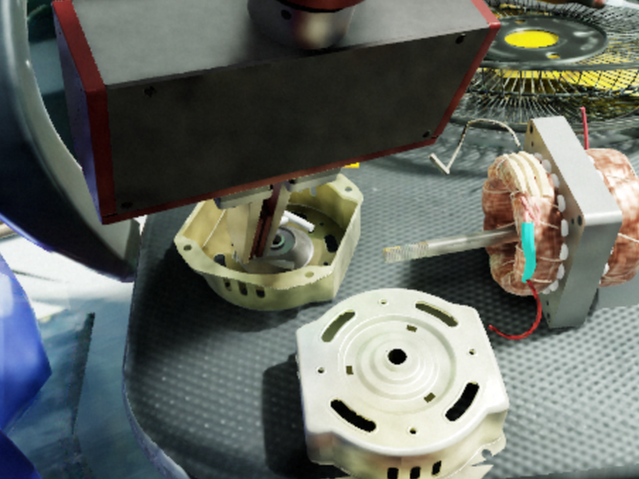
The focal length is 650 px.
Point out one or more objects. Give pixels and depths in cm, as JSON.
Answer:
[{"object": "grey stator", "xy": [594, 190], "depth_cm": 29.2}, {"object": "fan component", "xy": [577, 44], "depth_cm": 47.6}, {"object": "metal motor housing", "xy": [412, 375], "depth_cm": 28.5}, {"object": "steel rotor shaft", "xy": [477, 242], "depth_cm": 32.6}]

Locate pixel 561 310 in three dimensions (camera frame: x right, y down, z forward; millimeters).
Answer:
(120, 35, 323)

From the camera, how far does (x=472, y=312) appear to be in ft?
1.014

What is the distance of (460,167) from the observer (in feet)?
1.415

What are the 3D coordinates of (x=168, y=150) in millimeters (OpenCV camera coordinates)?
(-54, -32, 232)

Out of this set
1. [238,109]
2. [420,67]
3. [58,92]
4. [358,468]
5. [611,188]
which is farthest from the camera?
[58,92]

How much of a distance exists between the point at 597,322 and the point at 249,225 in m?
0.185

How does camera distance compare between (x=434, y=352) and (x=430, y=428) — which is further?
(x=434, y=352)

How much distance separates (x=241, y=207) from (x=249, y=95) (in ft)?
0.338

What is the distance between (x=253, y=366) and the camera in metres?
0.327

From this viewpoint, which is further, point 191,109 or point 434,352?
point 434,352

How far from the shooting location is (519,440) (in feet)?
0.961

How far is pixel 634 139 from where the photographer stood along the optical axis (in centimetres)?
44.4

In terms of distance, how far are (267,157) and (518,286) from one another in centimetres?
14.2

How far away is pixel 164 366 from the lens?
1.083 ft

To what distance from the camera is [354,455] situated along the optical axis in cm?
27.3

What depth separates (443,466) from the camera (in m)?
0.276

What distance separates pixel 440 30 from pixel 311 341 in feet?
0.480
